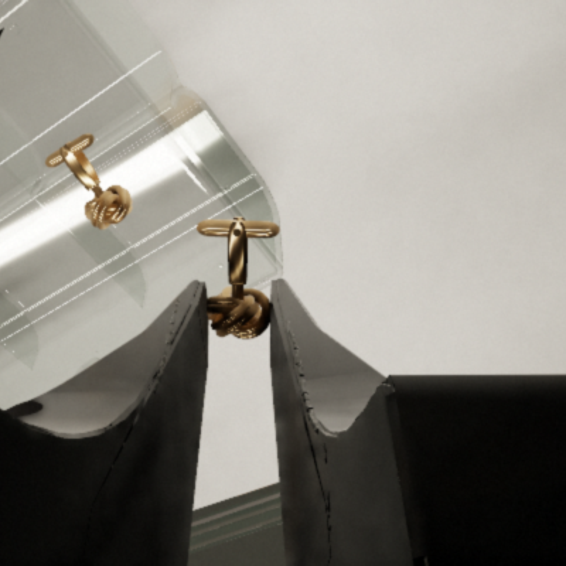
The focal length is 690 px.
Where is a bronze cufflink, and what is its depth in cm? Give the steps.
Pixel: (231, 307)
Edge pixels: (226, 335), (239, 216)
Size in pixels = sqrt((239 - 226)^2 + (335 - 216)^2) = 120 px
True size ≈ 2.5 cm
Depth = focal length * true size / size in pixels = 690 * 2.5 / 120 = 14.4 cm
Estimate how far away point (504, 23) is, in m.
0.23
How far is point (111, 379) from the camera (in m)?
0.09
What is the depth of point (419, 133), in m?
0.25
